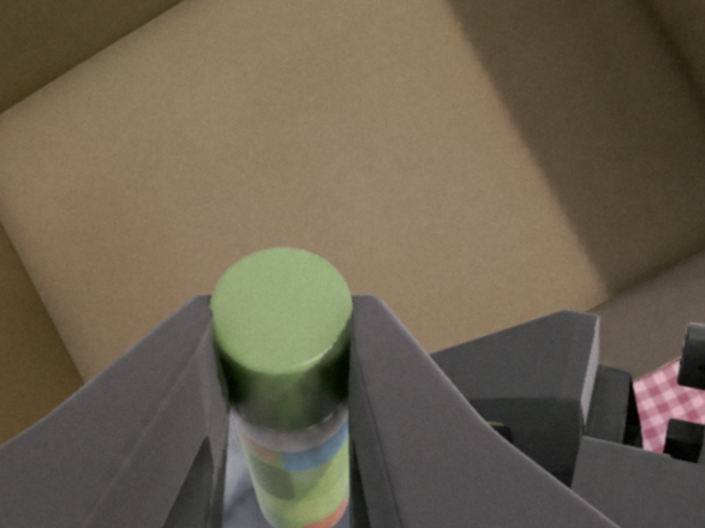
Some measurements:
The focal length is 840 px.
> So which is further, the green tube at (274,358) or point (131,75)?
Point (131,75).
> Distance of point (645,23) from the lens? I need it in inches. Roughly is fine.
13 in.
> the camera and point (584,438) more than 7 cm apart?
Yep.
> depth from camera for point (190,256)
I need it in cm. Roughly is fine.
36 cm.
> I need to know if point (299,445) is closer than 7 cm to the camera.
Nope.
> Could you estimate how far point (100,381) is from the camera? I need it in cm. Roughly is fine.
6 cm.
